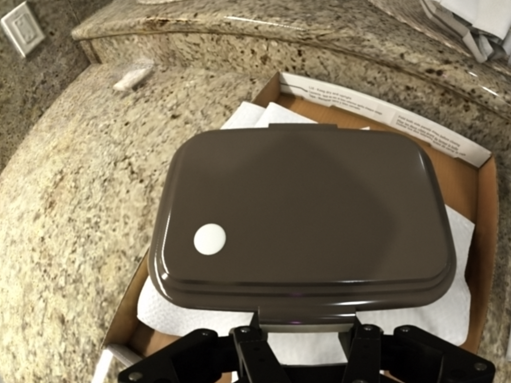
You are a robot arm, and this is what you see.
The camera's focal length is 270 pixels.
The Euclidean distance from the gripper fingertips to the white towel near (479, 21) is 39.3 centimeters.
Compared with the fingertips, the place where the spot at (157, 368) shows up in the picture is lower.
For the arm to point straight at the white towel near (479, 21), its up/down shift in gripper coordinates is 31.9 centimeters up.
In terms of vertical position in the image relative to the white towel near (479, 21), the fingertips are further down.
